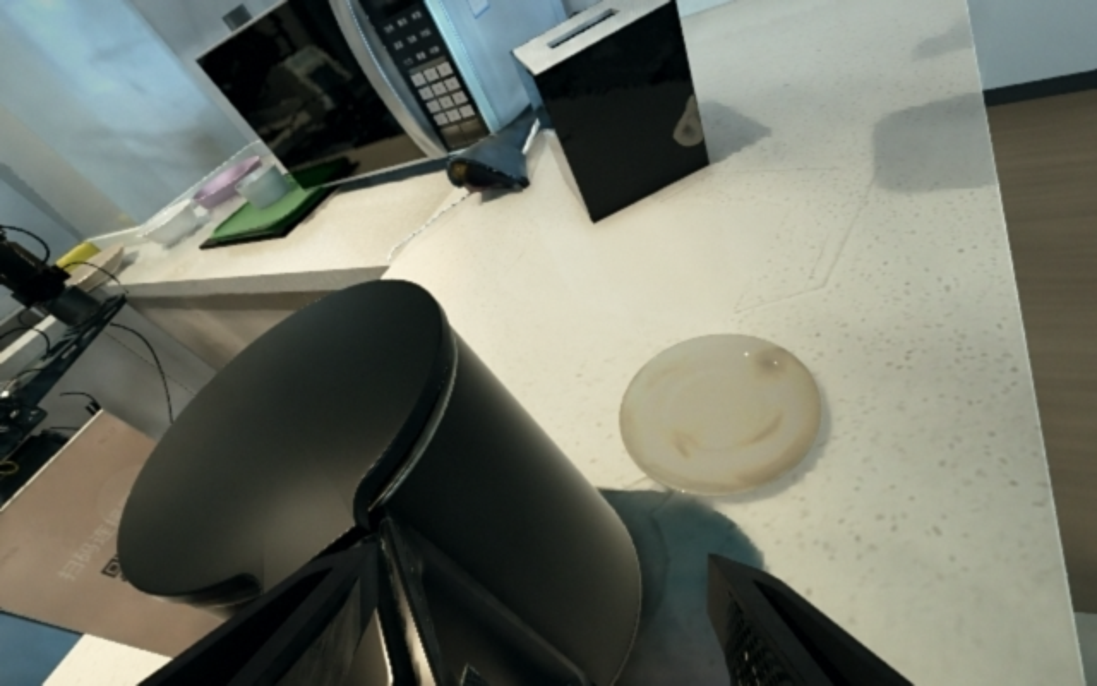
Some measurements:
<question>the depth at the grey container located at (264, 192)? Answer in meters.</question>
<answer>1.00m</answer>
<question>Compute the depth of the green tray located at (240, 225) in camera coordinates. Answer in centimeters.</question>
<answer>101cm</answer>
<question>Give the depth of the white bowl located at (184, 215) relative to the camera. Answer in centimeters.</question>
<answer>124cm</answer>
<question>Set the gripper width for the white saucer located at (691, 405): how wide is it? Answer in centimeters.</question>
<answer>11cm</answer>
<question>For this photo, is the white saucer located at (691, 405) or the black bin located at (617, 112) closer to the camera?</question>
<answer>The white saucer</answer>
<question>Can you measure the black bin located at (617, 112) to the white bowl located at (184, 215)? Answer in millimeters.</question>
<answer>1271mm</answer>
